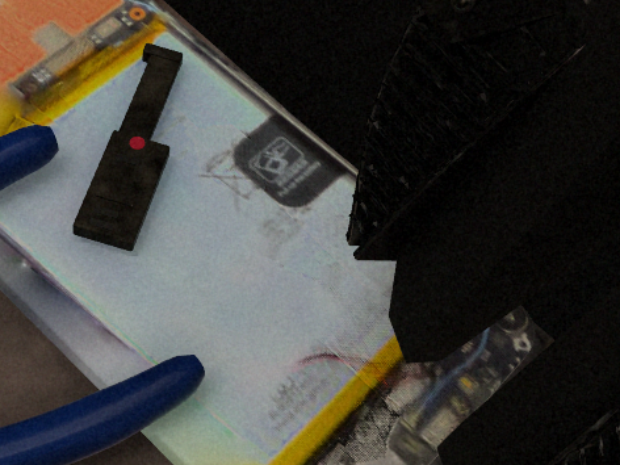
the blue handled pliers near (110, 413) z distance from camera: 197 mm
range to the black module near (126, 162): 231 mm
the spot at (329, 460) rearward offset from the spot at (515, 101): 60 mm
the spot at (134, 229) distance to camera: 223 mm
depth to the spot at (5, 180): 221 mm
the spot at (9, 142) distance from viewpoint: 219 mm
